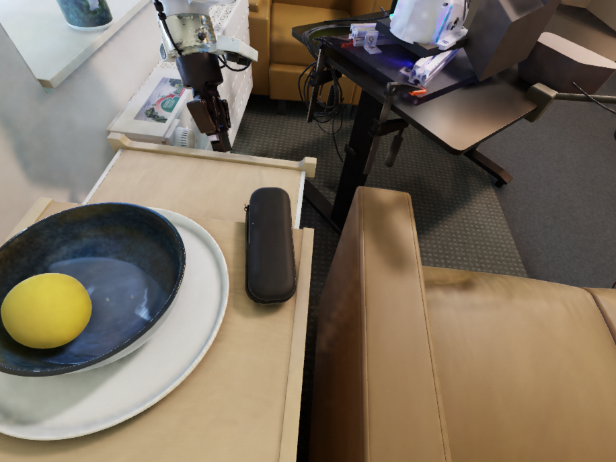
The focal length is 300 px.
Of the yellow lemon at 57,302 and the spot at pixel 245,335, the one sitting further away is the spot at pixel 245,335.
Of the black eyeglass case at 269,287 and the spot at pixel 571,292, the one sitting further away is the spot at pixel 571,292.
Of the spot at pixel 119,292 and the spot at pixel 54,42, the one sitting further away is the spot at pixel 54,42.
